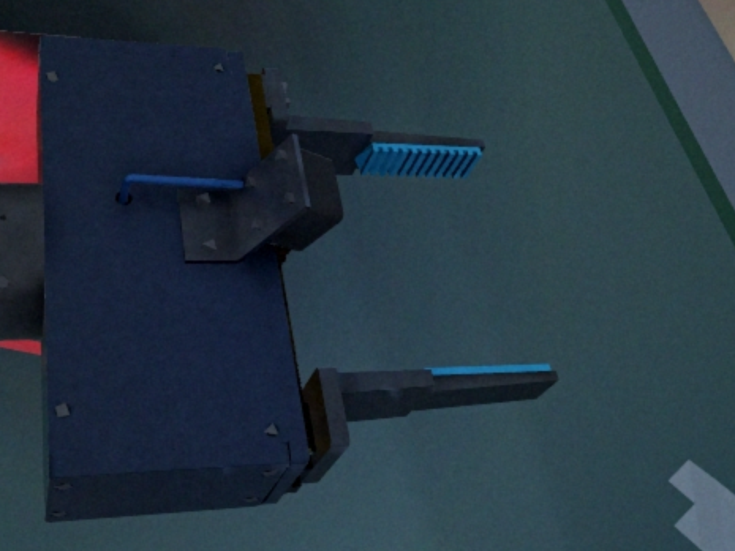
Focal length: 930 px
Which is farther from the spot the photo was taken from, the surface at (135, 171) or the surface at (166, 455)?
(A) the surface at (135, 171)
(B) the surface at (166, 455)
A
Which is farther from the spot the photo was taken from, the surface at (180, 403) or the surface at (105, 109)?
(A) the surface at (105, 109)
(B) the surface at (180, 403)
A
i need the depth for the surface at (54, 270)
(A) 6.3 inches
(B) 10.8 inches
B
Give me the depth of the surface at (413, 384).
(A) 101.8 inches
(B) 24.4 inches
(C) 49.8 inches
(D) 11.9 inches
D
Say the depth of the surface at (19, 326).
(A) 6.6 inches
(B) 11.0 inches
B
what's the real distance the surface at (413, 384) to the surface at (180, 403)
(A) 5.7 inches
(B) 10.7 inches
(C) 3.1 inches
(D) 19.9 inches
C
